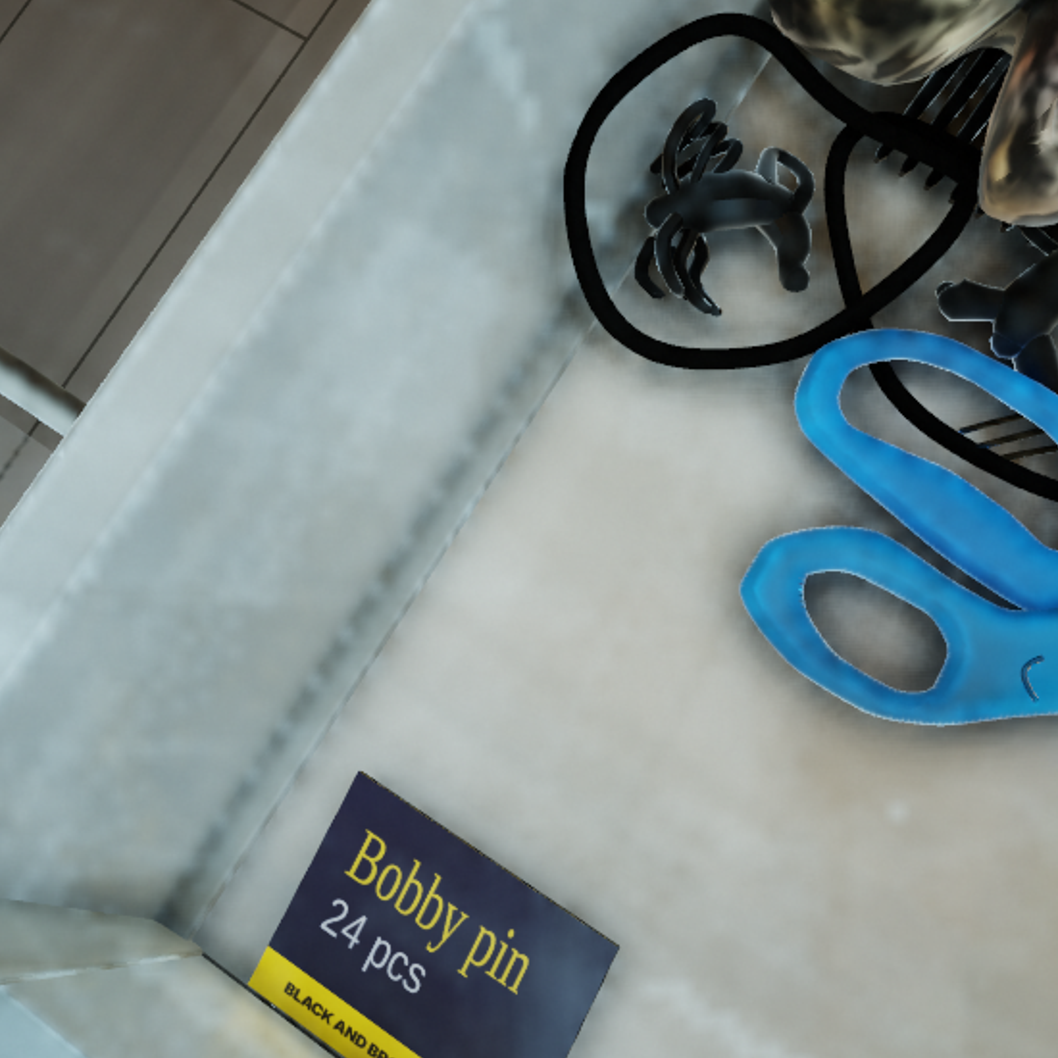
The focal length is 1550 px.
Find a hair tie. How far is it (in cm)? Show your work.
Pixel: (658, 351)
Opposite edges: (588, 108), (876, 312)
Span in the image = √((876 - 588)² + (312 - 108)²) = 353 px
Physical span ≈ 5.9 cm
Depth = focal length × physical span / span in the image = 1550 × 5.9 / 353 = 25.9 cm
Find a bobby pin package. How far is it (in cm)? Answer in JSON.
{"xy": [381, 974], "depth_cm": 25.1}
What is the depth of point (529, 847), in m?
0.255
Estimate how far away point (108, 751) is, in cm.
22.8
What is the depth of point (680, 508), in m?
0.265
